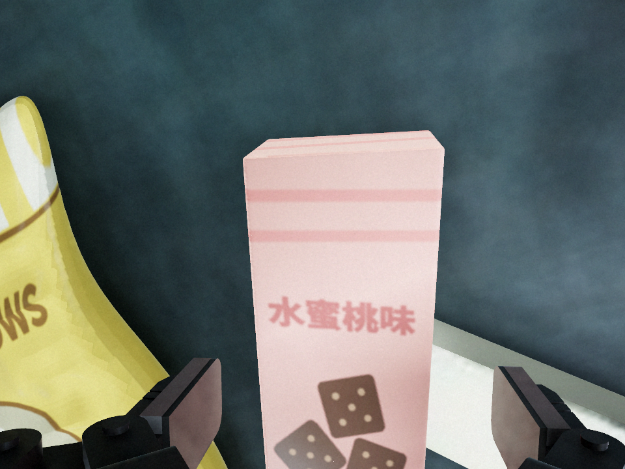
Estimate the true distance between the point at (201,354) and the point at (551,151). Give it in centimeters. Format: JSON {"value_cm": 17.5}
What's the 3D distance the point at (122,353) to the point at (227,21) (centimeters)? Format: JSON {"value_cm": 14.2}
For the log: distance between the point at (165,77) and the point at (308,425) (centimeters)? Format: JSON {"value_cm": 14.4}
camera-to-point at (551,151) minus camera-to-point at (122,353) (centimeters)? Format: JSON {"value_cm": -5.1}
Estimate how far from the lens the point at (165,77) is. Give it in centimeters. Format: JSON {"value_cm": 20.2}
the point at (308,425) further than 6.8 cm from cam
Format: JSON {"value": true}
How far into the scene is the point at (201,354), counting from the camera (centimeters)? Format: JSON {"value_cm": 23.6}
